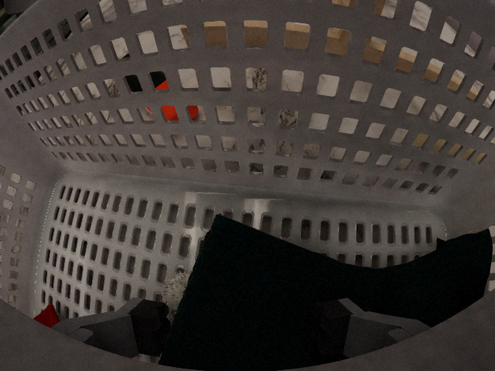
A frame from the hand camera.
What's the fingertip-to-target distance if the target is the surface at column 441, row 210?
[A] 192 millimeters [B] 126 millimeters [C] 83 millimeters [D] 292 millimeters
B
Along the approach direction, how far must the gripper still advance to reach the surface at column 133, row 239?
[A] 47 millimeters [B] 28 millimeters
B
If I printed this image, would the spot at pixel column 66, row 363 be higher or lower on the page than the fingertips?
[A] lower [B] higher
A
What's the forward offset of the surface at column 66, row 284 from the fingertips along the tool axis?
22 millimeters
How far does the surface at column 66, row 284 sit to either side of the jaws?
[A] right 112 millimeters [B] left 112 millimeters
B
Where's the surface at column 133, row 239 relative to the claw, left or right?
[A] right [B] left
B
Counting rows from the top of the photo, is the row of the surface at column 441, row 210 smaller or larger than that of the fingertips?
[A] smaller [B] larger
A
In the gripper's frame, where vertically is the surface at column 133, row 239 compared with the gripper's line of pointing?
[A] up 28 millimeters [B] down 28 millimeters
A
